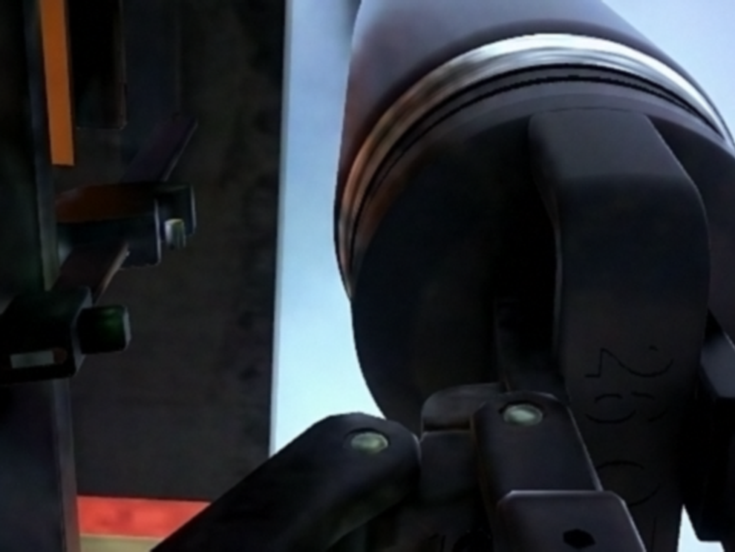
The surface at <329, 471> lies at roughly 114 mm from the camera.
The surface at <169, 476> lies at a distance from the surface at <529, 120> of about 1246 mm.
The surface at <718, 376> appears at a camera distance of 138 mm.
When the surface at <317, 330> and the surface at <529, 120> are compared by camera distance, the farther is the surface at <317, 330>.
